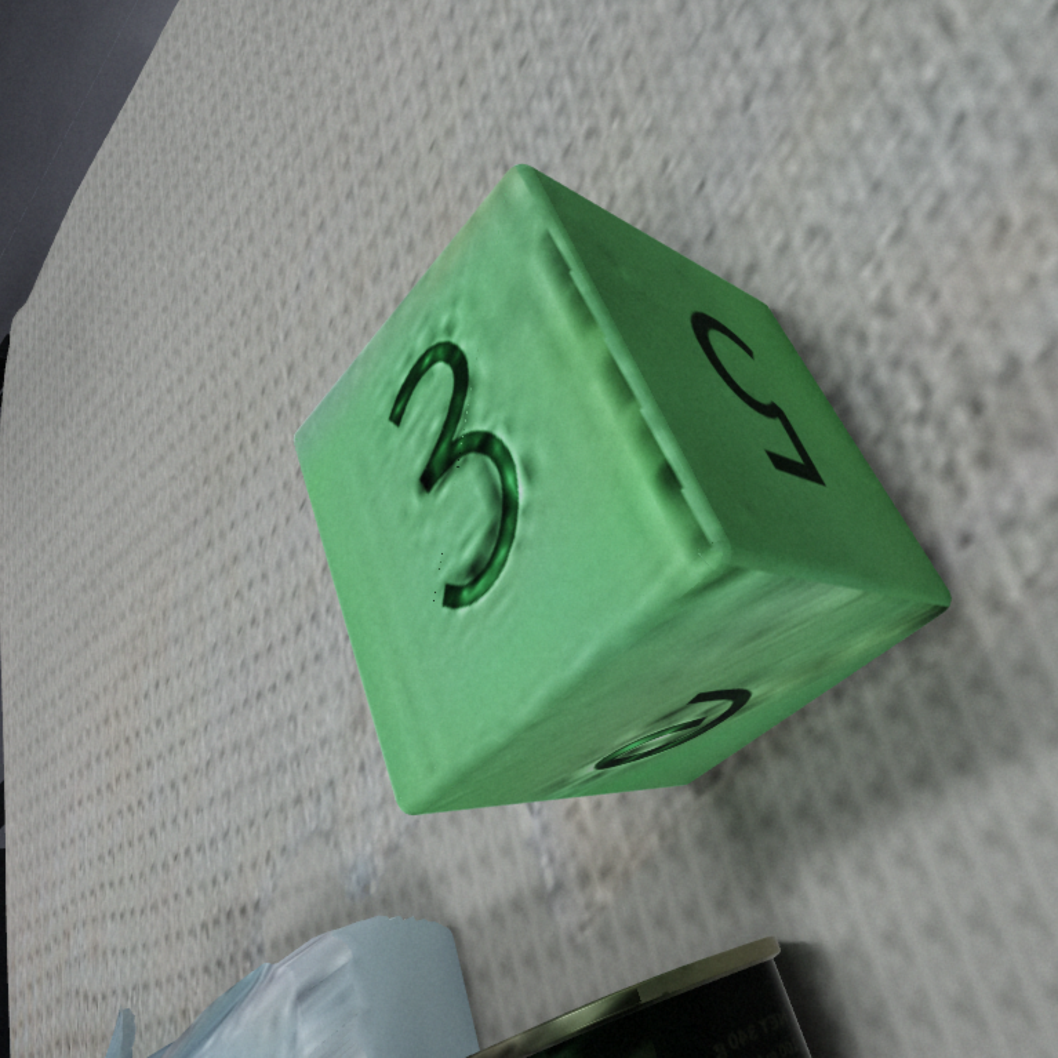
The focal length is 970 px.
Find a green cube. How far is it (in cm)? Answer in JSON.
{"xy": [610, 466], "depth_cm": 12.0}
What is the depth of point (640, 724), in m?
0.144
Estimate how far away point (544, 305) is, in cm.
13.2
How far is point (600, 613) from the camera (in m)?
0.118
